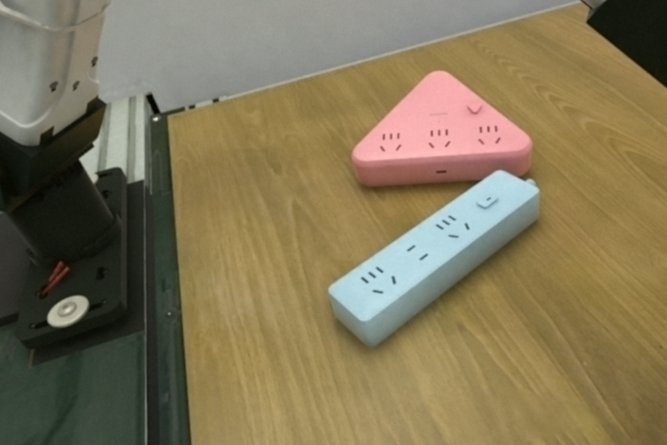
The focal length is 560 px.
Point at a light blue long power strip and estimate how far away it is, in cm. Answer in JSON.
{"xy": [363, 304], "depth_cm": 35.2}
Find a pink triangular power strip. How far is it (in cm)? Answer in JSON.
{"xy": [447, 133], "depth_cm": 47.5}
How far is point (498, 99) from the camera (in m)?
0.578
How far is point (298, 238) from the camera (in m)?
0.453
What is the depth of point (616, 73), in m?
0.589
